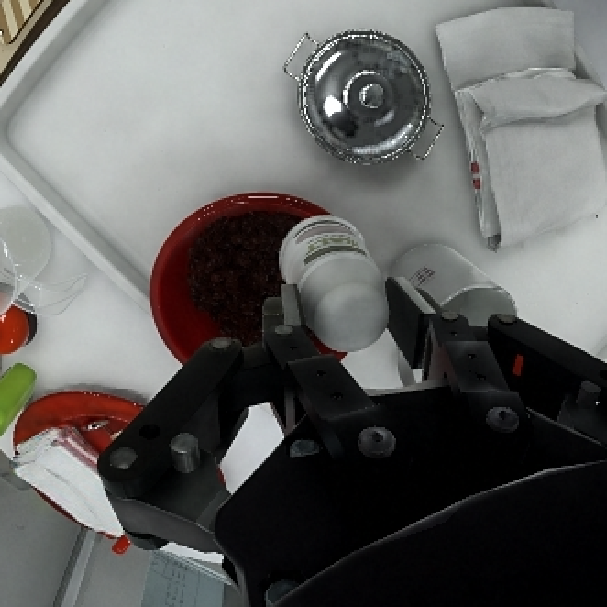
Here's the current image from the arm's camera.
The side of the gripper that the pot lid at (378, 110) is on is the right.
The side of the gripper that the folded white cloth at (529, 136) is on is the right.
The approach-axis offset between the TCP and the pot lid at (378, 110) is 5.4 inches.
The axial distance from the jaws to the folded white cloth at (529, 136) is 6.2 inches.
